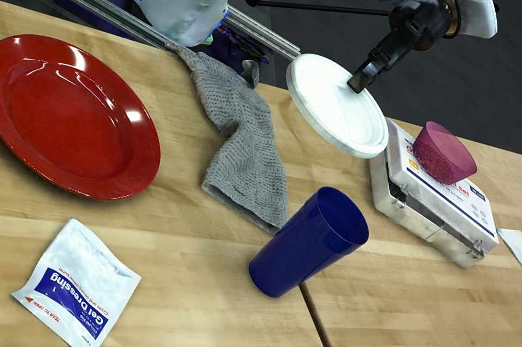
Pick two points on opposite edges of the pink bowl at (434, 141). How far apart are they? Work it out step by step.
Physical size ≈ 10.7 cm
Opposite edges: (419, 132), (465, 178)
Size in pixels = √((465 − 419)² + (178 − 132)²) = 65 px
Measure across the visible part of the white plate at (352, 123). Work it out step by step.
Physical size ≈ 15.4 cm
Opposite edges: (291, 61), (382, 151)
Size in pixels = √((382 − 291)² + (151 − 61)²) = 128 px
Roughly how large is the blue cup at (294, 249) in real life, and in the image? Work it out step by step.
Physical size ≈ 16.6 cm
Opposite edges: (252, 281), (356, 205)
Size in pixels = √((356 − 252)² + (281 − 205)²) = 129 px
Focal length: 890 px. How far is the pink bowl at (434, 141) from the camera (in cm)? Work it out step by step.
Depth = focal length × physical size ÷ size in pixels = 890 × 10.7 ÷ 65 = 146.5 cm
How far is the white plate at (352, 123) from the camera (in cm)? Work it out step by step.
Depth = focal length × physical size ÷ size in pixels = 890 × 15.4 ÷ 128 = 107.1 cm
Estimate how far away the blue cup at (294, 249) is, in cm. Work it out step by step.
Depth = focal length × physical size ÷ size in pixels = 890 × 16.6 ÷ 129 = 114.5 cm
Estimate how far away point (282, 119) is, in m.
1.483
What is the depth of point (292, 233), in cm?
110.8
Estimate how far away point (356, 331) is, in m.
1.234
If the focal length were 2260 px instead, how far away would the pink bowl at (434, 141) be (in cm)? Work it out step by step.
Depth = focal length × physical size ÷ size in pixels = 2260 × 10.7 ÷ 65 = 372.0 cm
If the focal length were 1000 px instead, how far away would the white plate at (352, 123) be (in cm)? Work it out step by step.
Depth = focal length × physical size ÷ size in pixels = 1000 × 15.4 ÷ 128 = 120.3 cm
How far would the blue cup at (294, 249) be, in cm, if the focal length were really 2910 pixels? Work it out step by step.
Depth = focal length × physical size ÷ size in pixels = 2910 × 16.6 ÷ 129 = 374.5 cm
